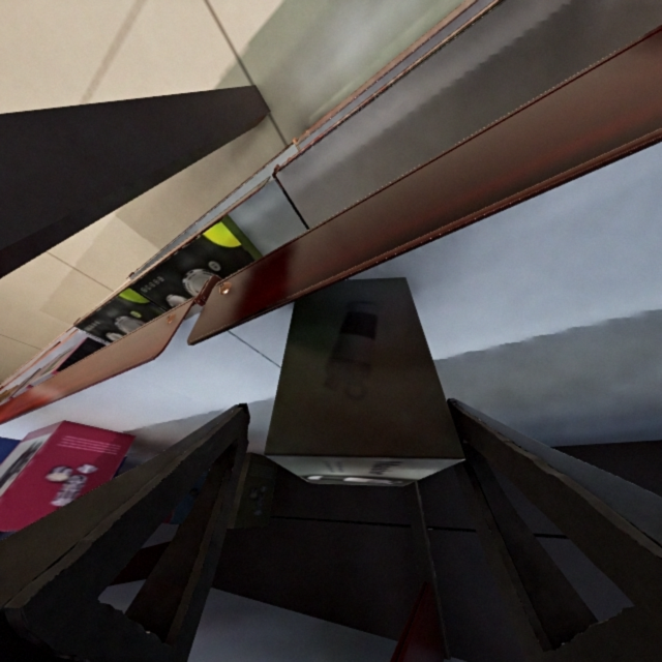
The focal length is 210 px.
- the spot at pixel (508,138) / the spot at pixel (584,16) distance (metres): 0.385
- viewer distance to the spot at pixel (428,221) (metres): 0.082
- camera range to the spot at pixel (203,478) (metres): 0.632
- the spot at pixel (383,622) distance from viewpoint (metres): 0.433
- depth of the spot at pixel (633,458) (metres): 0.396
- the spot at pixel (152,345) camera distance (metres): 0.164
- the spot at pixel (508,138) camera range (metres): 0.085
